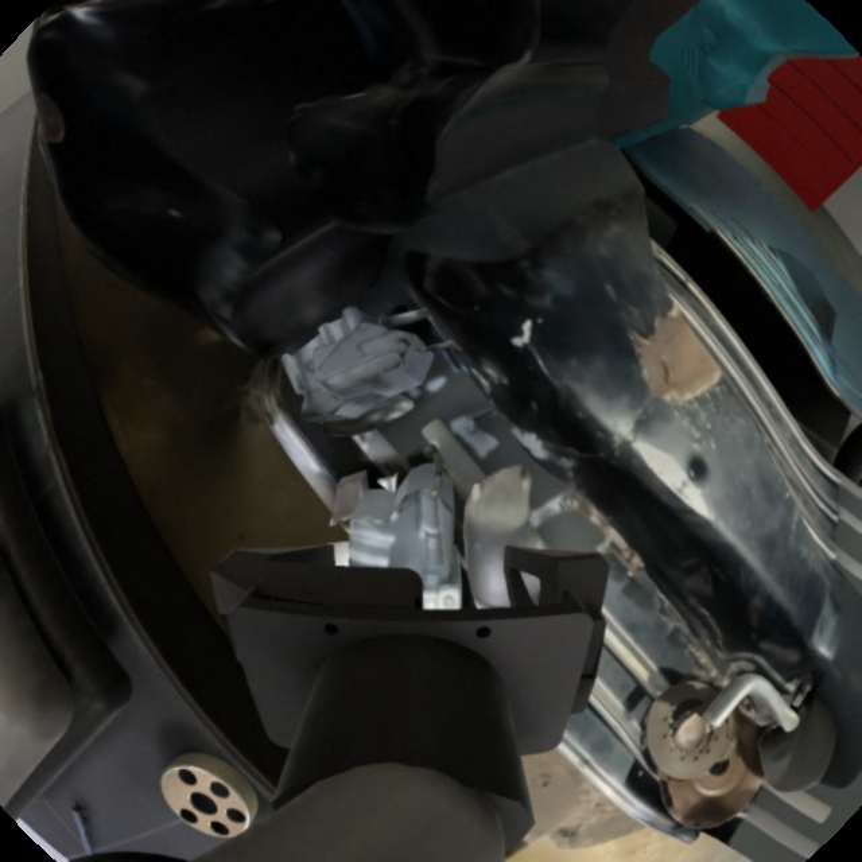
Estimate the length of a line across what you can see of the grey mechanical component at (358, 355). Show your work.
Actual size ≈ 8.3 cm
Edge pixels: (332, 322), (404, 413)
Size in pixels = √((404 - 332)² + (413 - 322)²) = 116 px
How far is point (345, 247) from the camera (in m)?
0.214
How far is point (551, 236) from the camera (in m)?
0.206
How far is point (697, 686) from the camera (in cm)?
23.3
